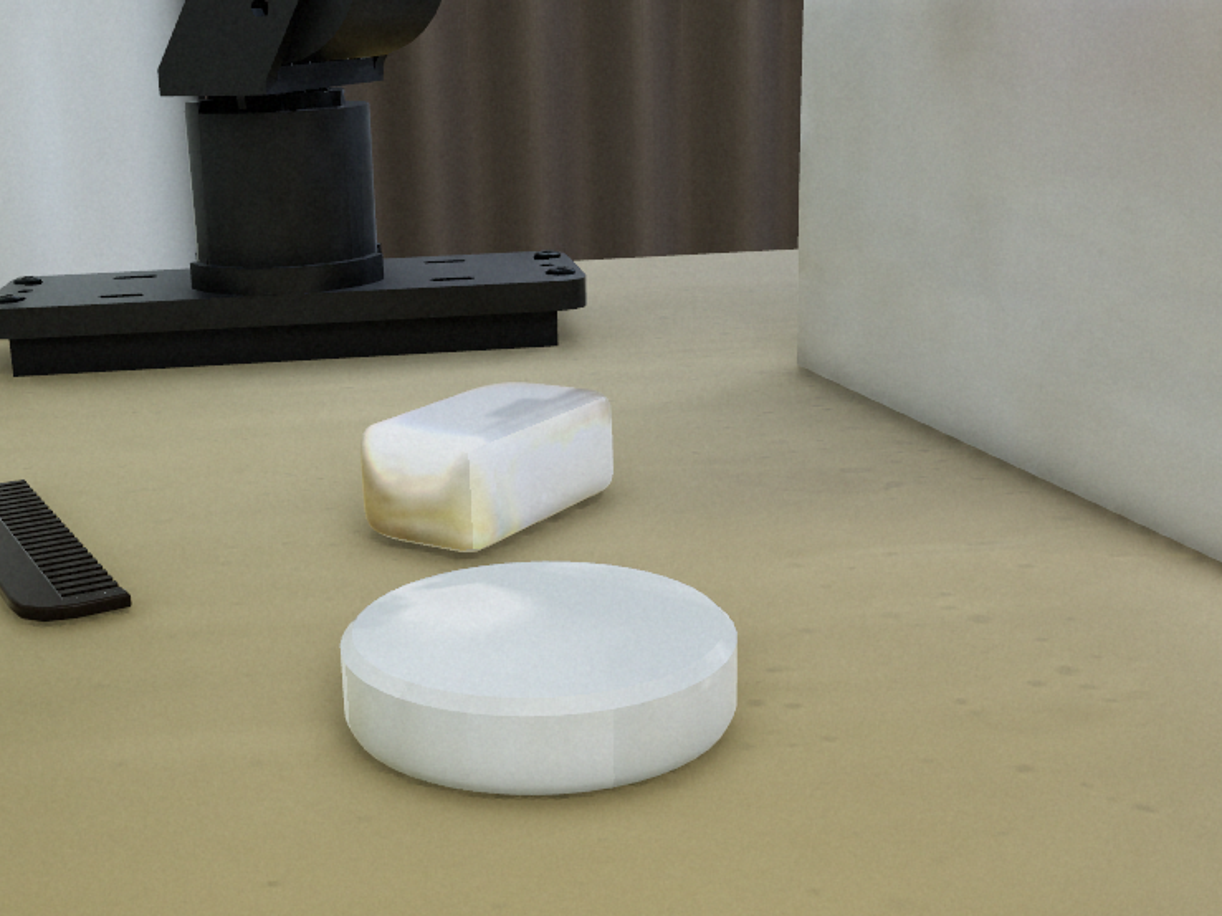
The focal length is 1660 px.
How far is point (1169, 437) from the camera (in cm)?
33.7
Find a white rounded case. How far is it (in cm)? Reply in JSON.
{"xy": [457, 473], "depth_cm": 34.1}
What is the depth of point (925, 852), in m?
0.22
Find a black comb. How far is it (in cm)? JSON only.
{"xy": [25, 551], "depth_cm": 35.3}
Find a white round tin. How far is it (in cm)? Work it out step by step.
Position in the image: (498, 658)
Edges: (342, 678), (737, 678)
Size in the image = 737 - 342 = 395 px
Actual size ≈ 6.1 cm
Depth = focal length * actual size / size in the image = 1660 * 6.1 / 395 = 25.6 cm
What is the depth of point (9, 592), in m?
0.33
